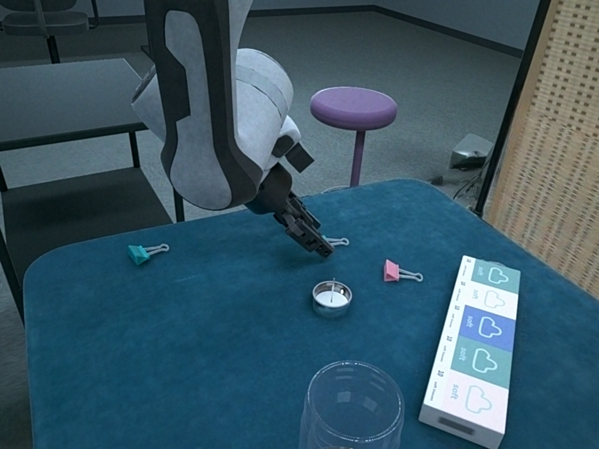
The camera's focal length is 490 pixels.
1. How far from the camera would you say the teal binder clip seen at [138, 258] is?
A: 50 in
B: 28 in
B
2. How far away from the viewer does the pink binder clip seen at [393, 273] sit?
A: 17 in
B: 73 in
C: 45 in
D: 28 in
D
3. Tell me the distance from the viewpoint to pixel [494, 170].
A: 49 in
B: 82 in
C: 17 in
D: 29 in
A
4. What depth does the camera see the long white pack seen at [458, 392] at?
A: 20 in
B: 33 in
A
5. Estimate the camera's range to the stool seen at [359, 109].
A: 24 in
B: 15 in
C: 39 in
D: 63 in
D
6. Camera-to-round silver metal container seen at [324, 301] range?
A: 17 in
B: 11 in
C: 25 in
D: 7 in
C
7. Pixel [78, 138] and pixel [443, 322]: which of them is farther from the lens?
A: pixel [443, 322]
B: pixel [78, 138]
B
